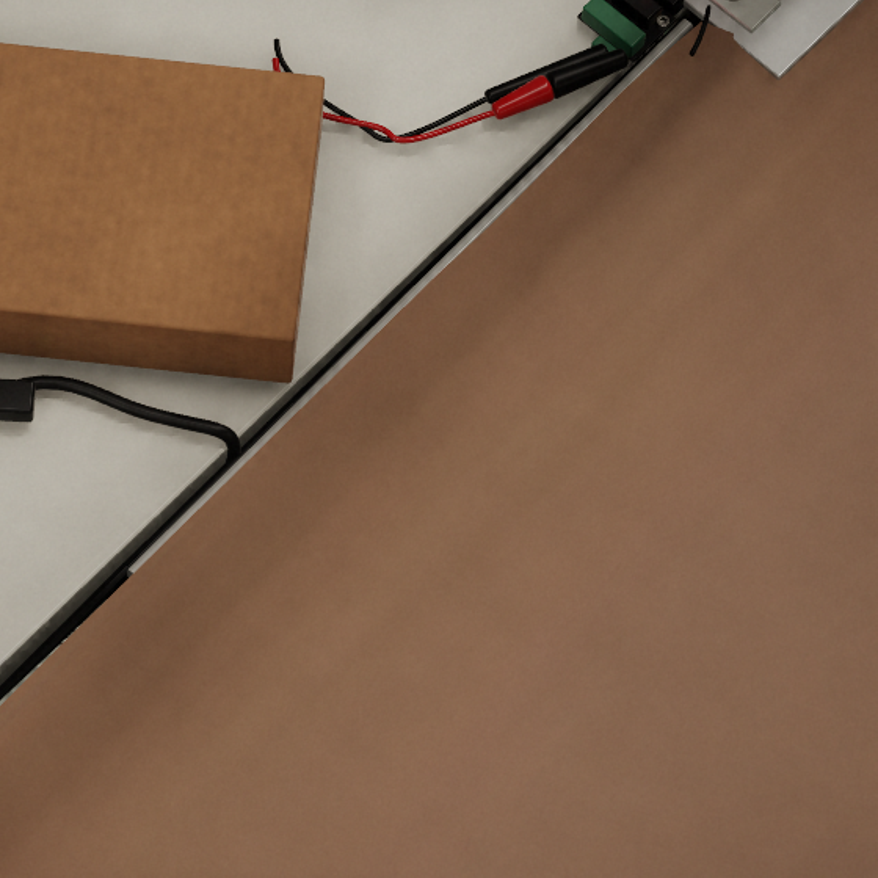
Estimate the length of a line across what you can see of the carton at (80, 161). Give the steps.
True size ~ 13.7 cm
Opposite edges: (60, 359), (92, 51)
Apparent size = sqrt((92 - 60)**2 + (359 - 51)**2) = 310 px
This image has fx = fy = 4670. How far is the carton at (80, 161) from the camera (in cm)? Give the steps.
Depth = focal length * true size / apparent size = 4670 * 13.7 / 310 = 206.4 cm
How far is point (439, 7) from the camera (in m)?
2.11
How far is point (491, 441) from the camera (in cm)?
201.7
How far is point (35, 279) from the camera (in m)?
2.00
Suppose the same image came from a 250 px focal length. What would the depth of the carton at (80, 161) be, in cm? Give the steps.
Depth = focal length * true size / apparent size = 250 * 13.7 / 310 = 11.0 cm
